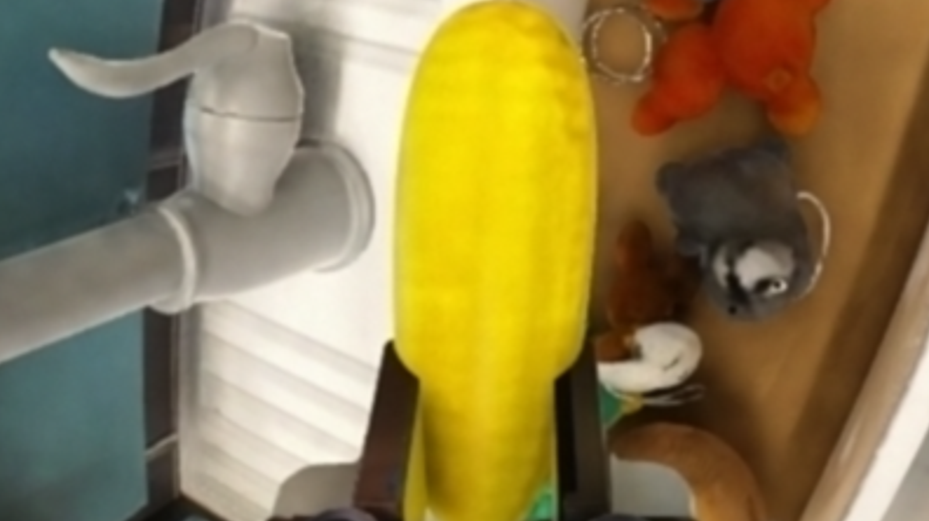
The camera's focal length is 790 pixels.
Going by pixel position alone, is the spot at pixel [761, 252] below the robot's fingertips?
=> No.
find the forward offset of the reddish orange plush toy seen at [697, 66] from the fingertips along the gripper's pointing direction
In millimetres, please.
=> 143 millimetres or so.
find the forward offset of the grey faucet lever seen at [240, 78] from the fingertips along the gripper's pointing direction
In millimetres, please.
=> 84 millimetres or so.
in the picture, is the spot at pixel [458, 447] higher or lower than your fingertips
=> The spot at pixel [458, 447] is lower in the picture.
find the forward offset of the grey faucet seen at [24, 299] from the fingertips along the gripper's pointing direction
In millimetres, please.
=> 17 millimetres or so.
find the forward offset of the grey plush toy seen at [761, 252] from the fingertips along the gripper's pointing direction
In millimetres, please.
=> 107 millimetres or so.
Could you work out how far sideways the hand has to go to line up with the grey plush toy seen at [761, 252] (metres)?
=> Close to 0.084 metres right.
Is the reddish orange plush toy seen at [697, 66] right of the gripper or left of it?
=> Should be right.
